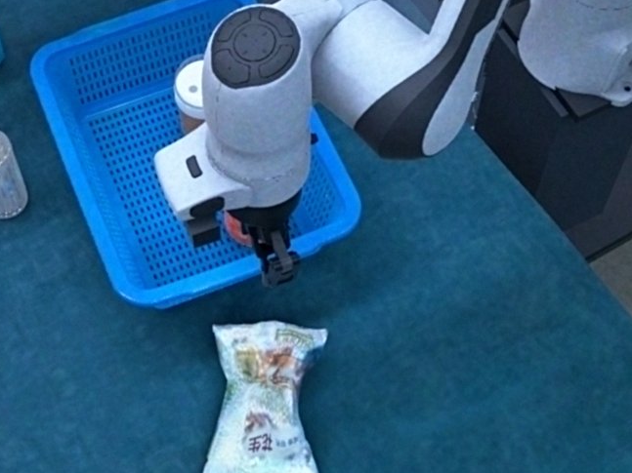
Now find how far the white snack bag at (269, 412) is from the basket at (117, 238). 0.26 m
Of the basket at (117, 238) and the spot at pixel (481, 116), which one is farther from the camera? the spot at pixel (481, 116)
What depth would a depth sensor at the camera report for the white snack bag at (269, 412)? 1.31 m
Which is closest to the camera between the spot at pixel (231, 22) and the spot at pixel (157, 217)? the spot at pixel (231, 22)
